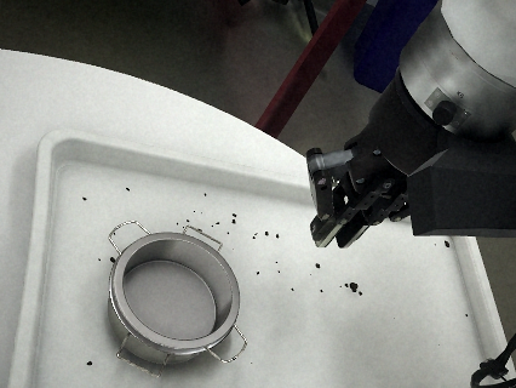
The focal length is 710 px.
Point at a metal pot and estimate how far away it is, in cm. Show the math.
Position in the image: (155, 283)
Endpoints: (113, 272), (239, 308)
Size in pixels = sqrt((239 - 113)^2 + (308 - 272)^2) = 131 px
Physical size ≈ 9.8 cm
Distance from the camera = focal length * physical size / size in pixels = 710 * 9.8 / 131 = 53.1 cm
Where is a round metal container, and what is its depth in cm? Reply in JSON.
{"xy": [149, 348], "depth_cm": 51.7}
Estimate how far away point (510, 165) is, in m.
0.429
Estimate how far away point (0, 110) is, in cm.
61.0
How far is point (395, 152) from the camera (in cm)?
45.9
